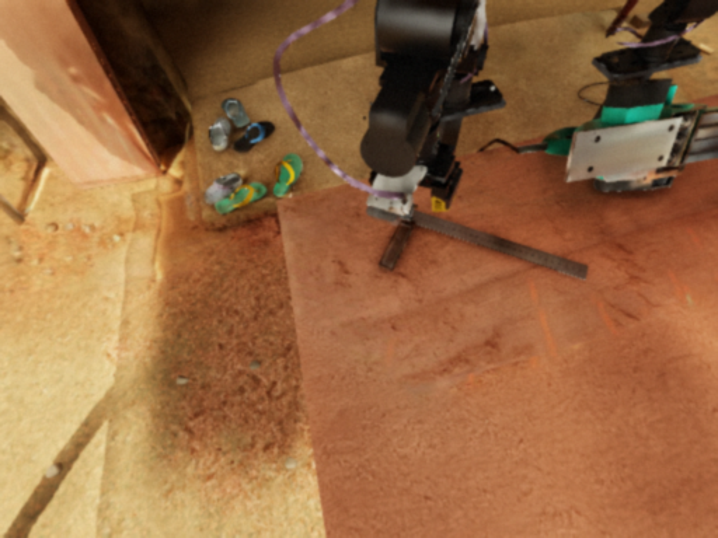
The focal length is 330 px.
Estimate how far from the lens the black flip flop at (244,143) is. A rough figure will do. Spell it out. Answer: one hundred fifty-seven centimetres
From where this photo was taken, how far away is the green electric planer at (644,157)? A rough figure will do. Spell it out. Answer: fifty-two centimetres
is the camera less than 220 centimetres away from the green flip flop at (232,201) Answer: yes
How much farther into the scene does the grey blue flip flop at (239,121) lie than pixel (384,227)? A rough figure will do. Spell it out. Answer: one hundred four centimetres
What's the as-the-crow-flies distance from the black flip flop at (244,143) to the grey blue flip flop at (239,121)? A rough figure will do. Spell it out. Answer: fifteen centimetres
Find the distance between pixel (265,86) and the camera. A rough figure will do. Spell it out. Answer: one hundred seventy centimetres
